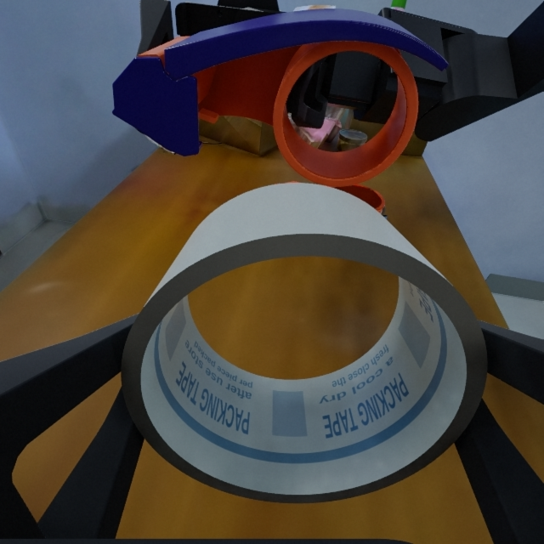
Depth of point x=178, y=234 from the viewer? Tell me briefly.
I'd estimate 44.3 cm.
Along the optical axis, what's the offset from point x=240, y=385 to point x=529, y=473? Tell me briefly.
I'd say -5.0 cm.
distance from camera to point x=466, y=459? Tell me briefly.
8.3 cm from the camera.
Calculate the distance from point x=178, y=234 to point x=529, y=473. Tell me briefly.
42.5 cm
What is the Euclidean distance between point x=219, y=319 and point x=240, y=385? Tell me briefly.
Approximately 22.2 cm.
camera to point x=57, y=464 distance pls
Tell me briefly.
I'd say 23.3 cm.
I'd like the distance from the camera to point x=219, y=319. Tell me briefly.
Depth: 34.3 cm.
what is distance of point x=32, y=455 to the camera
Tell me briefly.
23.6 cm or so.
